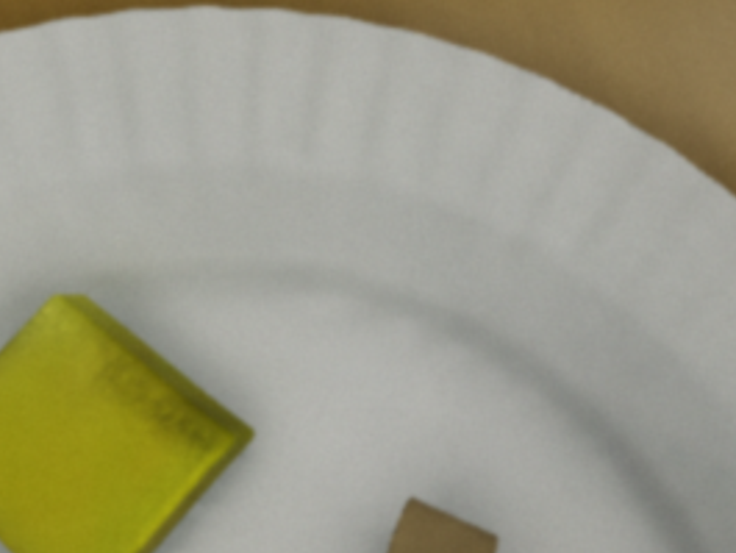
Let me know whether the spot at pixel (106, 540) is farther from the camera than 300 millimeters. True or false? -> false
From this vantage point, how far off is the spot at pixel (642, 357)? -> 193 millimeters
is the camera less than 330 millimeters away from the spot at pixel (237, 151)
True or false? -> true
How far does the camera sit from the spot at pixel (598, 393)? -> 197 millimeters
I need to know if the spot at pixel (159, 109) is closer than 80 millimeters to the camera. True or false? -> false
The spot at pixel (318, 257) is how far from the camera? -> 203 millimeters
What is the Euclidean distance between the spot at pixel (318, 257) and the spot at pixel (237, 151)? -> 19 millimeters
